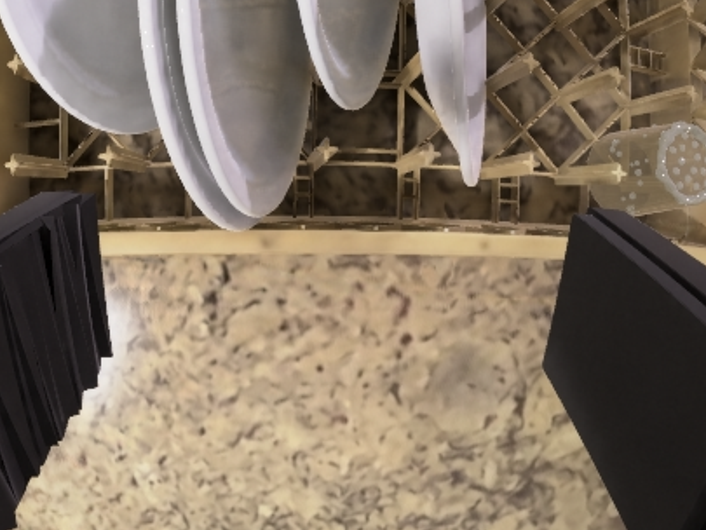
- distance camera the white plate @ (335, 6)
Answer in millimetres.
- 269 mm
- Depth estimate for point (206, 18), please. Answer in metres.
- 0.208 m
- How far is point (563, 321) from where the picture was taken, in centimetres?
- 8.3 cm
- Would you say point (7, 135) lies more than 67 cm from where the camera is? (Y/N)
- N
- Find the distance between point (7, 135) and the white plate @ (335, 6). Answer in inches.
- 9.0 in
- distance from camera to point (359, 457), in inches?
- 16.2 in
